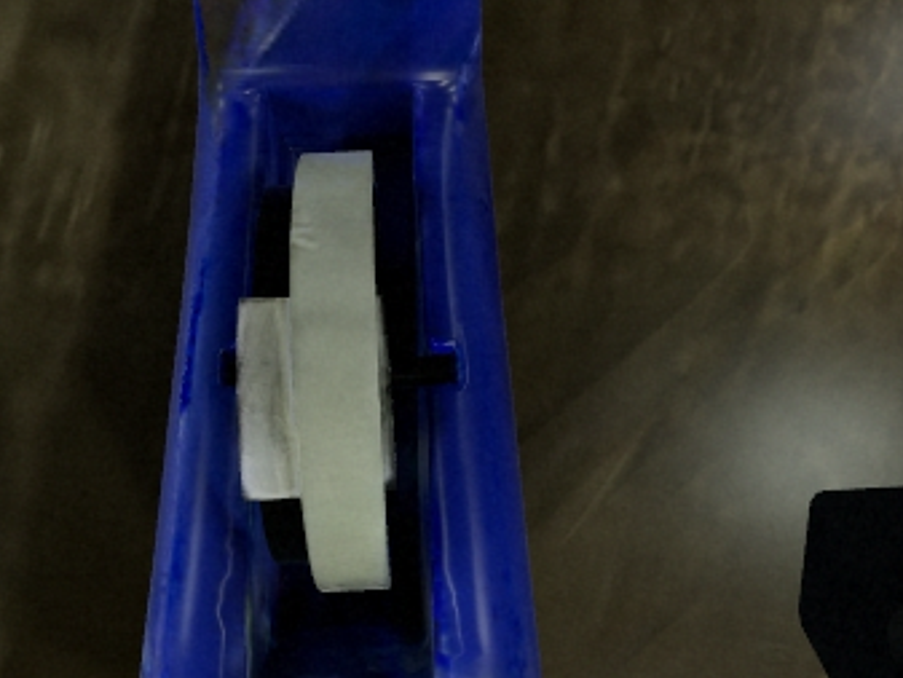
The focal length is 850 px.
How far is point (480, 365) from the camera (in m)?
0.159
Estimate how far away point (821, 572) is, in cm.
8.3
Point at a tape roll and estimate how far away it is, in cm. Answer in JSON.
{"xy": [320, 347], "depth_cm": 12.3}
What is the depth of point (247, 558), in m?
0.149
